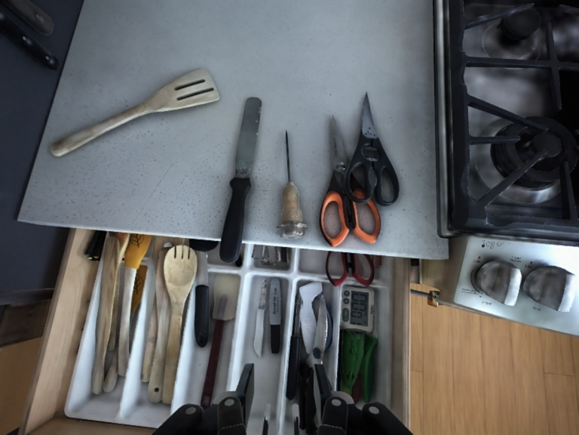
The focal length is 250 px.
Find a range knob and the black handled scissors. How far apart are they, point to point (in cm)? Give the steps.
Range knob: pixel (497, 281), depth ~ 33.4 cm
Black handled scissors: pixel (368, 132), depth ~ 40.1 cm
Gap in the image plane ~ 26.8 cm
Depth gap = 40.1 - 33.4 = 6.7 cm
Distance = sqrt(gap in the image plane**2 + depth gap**2) = sqrt(26.8**2 + 6.7**2) = 27.6 cm
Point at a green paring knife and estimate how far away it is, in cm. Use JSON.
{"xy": [367, 354], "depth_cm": 47.7}
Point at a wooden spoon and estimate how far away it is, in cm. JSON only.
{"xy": [177, 273], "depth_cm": 47.1}
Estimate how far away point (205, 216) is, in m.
0.392
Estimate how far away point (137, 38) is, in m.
0.457
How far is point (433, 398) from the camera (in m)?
1.135
